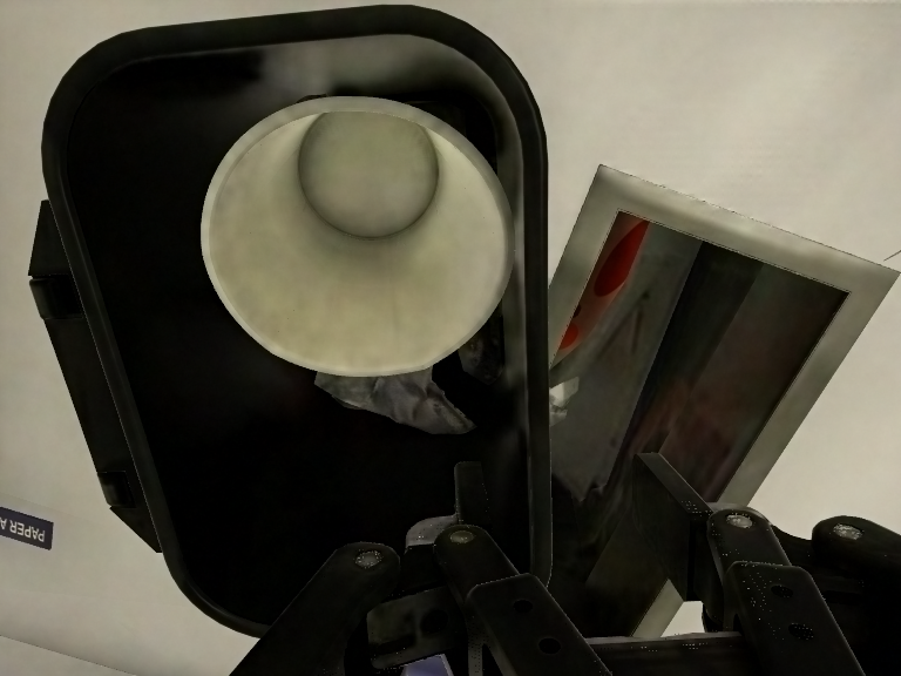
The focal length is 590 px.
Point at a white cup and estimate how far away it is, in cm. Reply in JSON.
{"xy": [390, 224], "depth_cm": 26.8}
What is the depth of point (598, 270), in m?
0.492
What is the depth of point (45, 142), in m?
0.146
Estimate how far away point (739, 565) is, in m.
0.098
